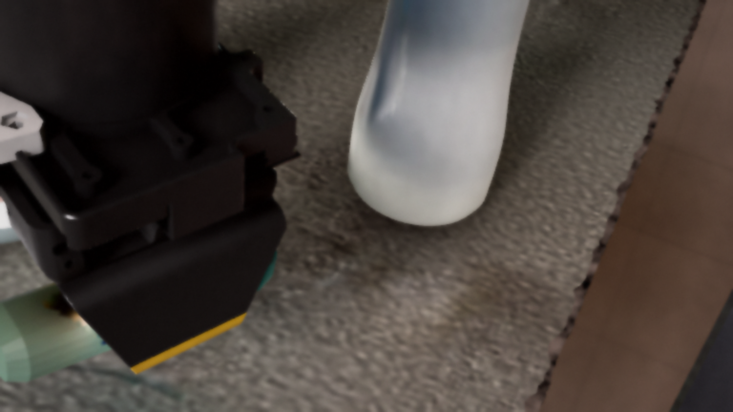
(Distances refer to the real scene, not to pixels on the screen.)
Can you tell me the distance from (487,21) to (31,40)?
0.21 metres

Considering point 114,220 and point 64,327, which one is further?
point 64,327

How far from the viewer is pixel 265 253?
271mm

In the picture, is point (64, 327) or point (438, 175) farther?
point (438, 175)

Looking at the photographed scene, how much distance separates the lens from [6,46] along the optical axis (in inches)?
8.56

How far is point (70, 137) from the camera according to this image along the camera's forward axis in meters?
0.23

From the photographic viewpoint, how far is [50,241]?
22.7 cm

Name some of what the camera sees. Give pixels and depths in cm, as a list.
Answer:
- white plastic bottle (450, 127): 41.4 cm

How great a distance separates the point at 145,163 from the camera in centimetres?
22.5

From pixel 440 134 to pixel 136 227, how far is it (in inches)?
8.49

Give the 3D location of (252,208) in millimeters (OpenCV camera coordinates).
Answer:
(-30, 1, 266)

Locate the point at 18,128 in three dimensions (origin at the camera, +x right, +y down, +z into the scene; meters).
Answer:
(-0.077, -0.017, 0.223)

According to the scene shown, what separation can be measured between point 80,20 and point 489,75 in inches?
8.86

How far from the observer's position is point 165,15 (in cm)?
21.8

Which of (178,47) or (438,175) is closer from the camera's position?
(178,47)

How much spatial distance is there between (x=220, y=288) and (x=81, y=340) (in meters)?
0.05

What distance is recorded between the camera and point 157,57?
22.3 cm

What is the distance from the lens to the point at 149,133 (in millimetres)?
233
